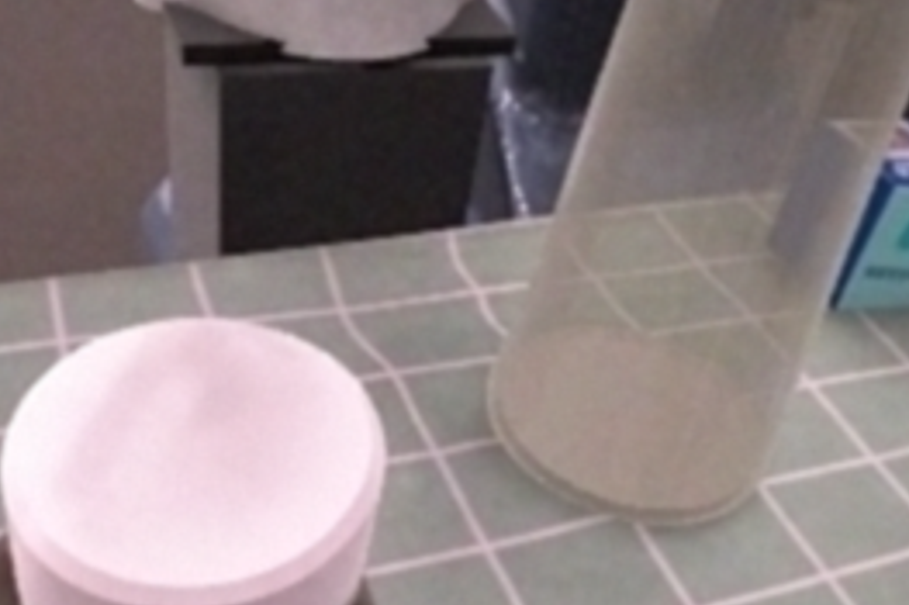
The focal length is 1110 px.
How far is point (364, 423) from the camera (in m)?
0.114
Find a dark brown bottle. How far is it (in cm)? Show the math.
Position in the image: (181, 565)
Opposite edges: (10, 547), (379, 486)
Apparent span = √((379 − 10)² + (547 − 486)²) = 374 px
Physical span ≈ 3.4 cm
Depth = focal length × physical span / apparent span = 1110 × 3.4 / 374 = 10.1 cm
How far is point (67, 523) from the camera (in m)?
0.099
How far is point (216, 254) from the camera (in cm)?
58.9
